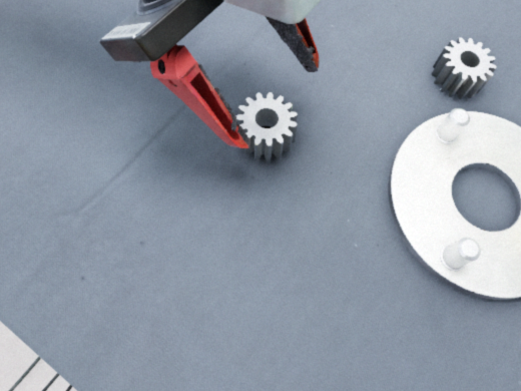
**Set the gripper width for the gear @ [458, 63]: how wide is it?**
~4.2 cm

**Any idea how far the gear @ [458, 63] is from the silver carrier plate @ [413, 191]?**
~10.8 cm

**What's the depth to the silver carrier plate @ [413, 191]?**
~30.3 cm

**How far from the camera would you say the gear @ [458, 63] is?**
~33.3 cm

